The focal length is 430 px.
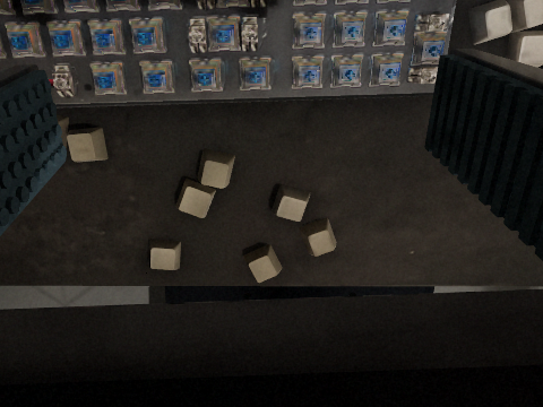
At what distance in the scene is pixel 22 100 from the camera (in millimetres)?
78

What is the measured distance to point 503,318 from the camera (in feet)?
0.08

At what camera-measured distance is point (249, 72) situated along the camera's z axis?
7.99 inches

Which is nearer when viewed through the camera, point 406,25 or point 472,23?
point 406,25

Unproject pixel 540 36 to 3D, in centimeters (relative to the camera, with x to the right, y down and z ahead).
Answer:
(13.6, -8.5, 22.4)

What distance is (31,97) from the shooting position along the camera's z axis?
8.2 cm

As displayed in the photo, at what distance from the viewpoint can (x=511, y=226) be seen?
2.91 inches

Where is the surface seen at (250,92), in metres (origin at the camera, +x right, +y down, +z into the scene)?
(-0.011, -0.056, 0.214)

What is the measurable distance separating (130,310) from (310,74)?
192mm

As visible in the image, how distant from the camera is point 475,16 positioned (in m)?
0.22

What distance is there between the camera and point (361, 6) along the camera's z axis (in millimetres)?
199

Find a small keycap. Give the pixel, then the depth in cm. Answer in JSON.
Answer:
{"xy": [322, 241], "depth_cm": 25.2}

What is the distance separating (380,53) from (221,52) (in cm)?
7.8

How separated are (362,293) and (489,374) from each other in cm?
79.3

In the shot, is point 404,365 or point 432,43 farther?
point 432,43

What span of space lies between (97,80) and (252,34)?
77 millimetres

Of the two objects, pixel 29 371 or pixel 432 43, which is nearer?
pixel 29 371

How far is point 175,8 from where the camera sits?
0.629 ft
